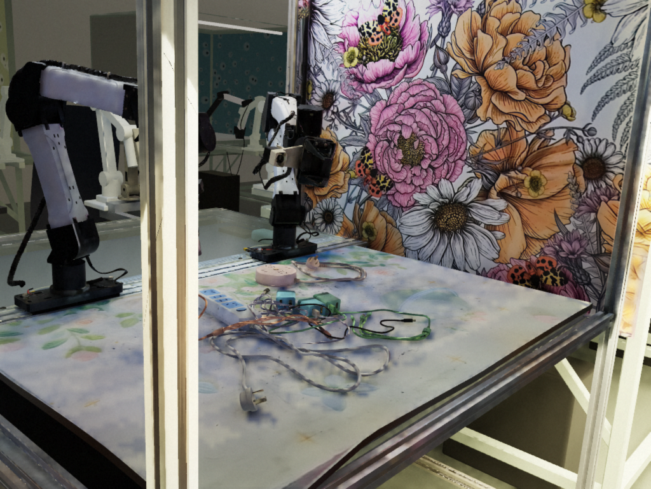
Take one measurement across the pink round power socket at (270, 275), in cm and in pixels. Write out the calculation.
True size ≈ 9.7 cm
Edges: (255, 275), (296, 275)
Size in the image = 296 − 255 = 41 px
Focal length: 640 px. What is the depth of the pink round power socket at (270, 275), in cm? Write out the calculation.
Distance from the camera = focal length × true size / size in the image = 640 × 9.7 / 41 = 151.4 cm
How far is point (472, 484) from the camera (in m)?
1.779
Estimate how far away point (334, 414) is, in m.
0.896
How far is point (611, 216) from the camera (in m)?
1.463
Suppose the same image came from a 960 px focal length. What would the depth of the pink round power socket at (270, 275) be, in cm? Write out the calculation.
Distance from the camera = focal length × true size / size in the image = 960 × 9.7 / 41 = 227.1 cm
